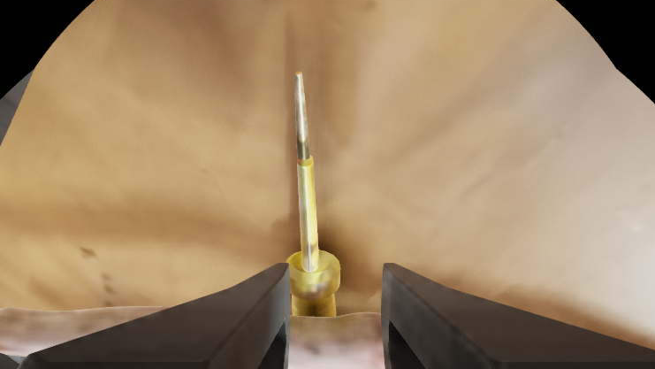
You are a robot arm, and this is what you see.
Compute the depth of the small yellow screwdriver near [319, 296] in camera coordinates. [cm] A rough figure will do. Roughly 16 cm from the viewpoint.
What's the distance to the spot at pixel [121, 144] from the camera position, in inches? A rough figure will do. Depth: 7 in.
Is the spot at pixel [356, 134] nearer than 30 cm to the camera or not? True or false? True
